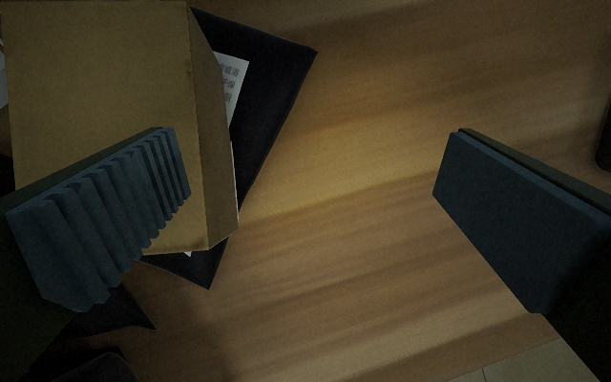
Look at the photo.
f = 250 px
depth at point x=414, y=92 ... 26.0 cm
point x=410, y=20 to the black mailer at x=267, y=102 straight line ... 18.6 cm
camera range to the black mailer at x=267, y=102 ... 20.2 cm
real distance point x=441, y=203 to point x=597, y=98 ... 36.4 cm
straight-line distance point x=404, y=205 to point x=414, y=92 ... 11.9 cm
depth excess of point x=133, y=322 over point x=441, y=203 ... 12.9 cm
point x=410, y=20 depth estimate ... 26.0 cm
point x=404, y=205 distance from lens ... 25.8 cm
